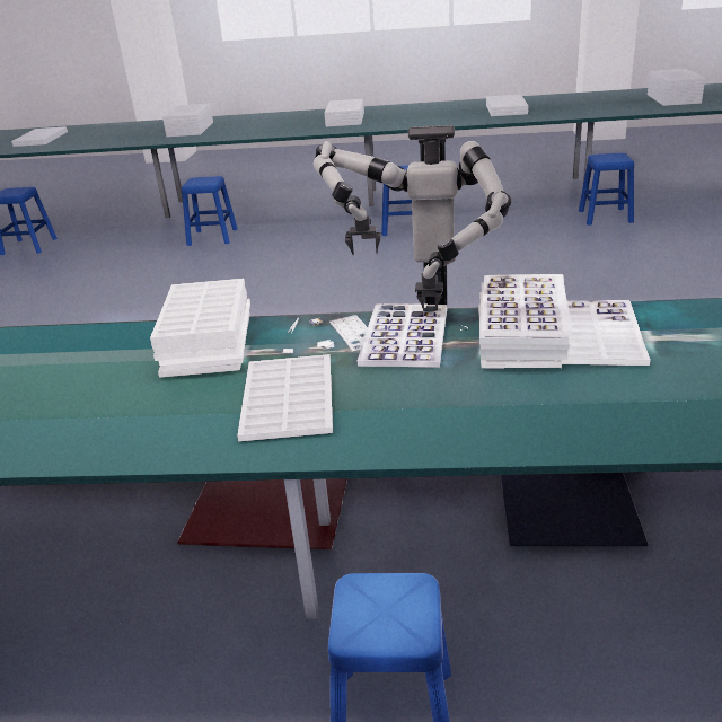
### Depth reading at the white tray near (306, 393) (cm)? Number only.
239

### From where the camera stands, is point (401, 297) or point (394, 553) closer?
point (394, 553)

### distance camera point (574, 334)
[cm] Number only.
261

### How far into the scene is point (695, 452), counting from the camera (cm)? Number only.
201

